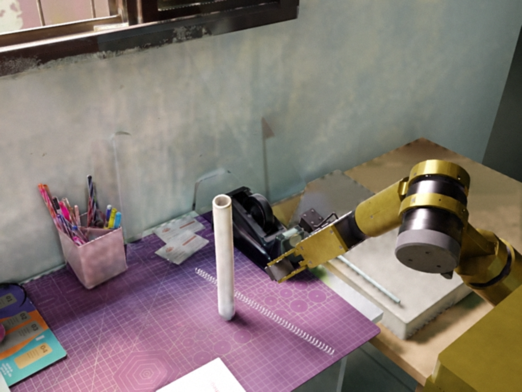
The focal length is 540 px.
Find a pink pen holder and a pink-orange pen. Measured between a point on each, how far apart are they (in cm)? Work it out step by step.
Pink pen holder: at (106, 259), depth ≈ 94.5 cm
Pink-orange pen: at (50, 209), depth ≈ 91.9 cm
Difference across the image ≈ 12.4 cm
Depth difference = 94.5 − 91.9 = 2.6 cm
Total distance = √(difference across the image² + depth difference²) = √(12.4² + 2.6²) = 12.7 cm
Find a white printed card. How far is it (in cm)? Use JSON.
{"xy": [185, 243], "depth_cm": 106.1}
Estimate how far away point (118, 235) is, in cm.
94.0
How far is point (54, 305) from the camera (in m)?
0.916
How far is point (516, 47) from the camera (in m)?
1.788
